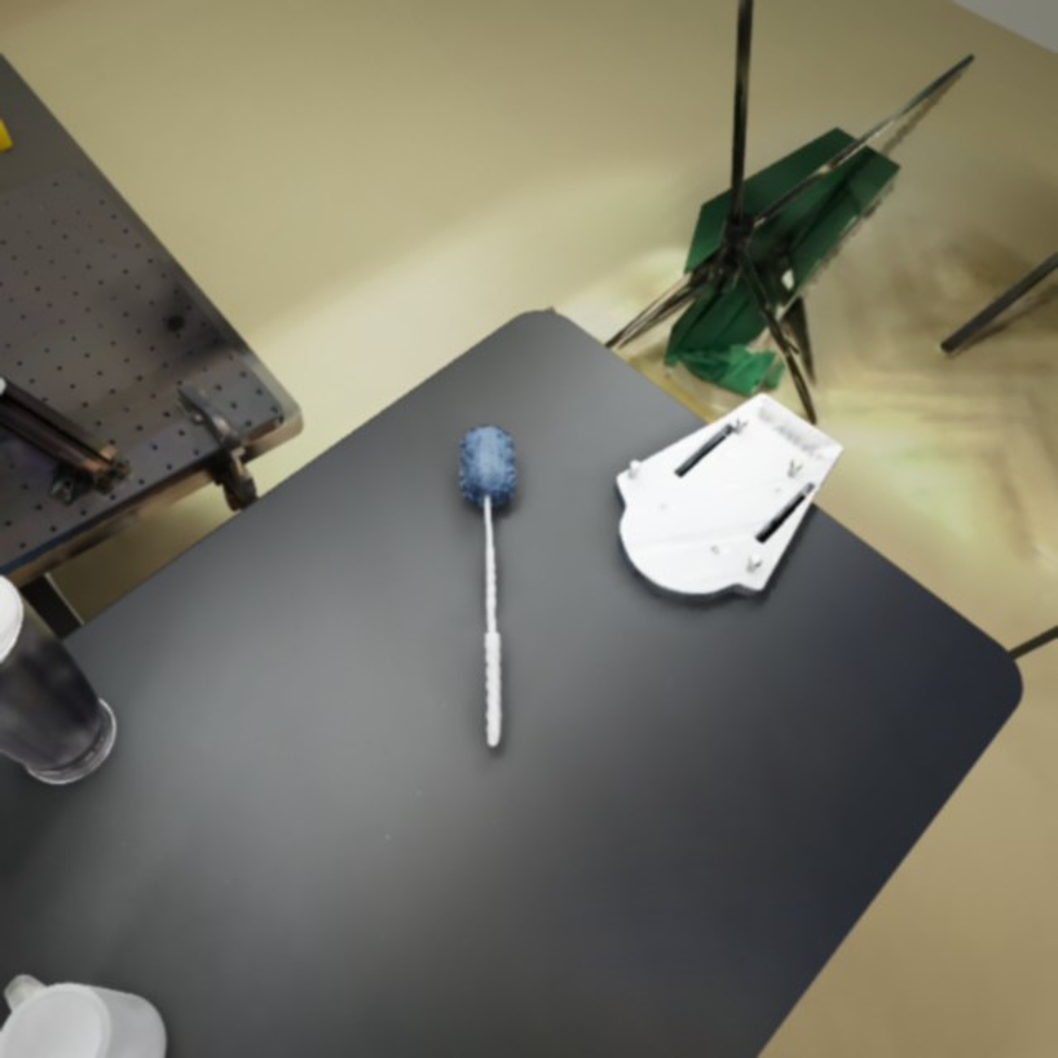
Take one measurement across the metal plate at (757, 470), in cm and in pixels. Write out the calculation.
Actual span ≈ 17.2 cm
Opposite edges: (649, 458), (791, 540)
Span in pixels = √((791 - 649)² + (540 - 458)²) = 164 px
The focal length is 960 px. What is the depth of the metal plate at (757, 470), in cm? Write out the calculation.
Depth = focal length · actual span / span in pixels = 960 · 17.2 / 164 = 100.7 cm
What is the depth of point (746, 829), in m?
0.858
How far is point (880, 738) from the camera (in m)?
0.910
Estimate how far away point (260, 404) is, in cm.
102.0
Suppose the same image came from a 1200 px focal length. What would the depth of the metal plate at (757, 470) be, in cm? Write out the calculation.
Depth = focal length · actual span / span in pixels = 1200 · 17.2 / 164 = 125.9 cm
